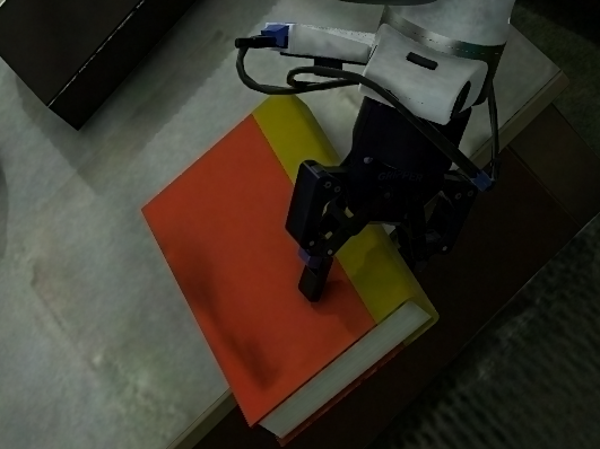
Find the distance between the surface at 248,102 and the camera. Tell me briefly.
=> About 5 feet.
For this image, determine the depth of the surface at 559,56. Tell me briefly.
=> Roughly 7 feet.
Estimate how far from the lens the surface at 392,63 is. Tell me briefly.
=> 4 feet, roughly.
Is the surface at 481,288 more remote from the camera than the surface at 276,417? Reply YES or NO.
=> YES
What depth does the camera see the surface at 191,231 at? Tell me briefly.
=> 5 feet.
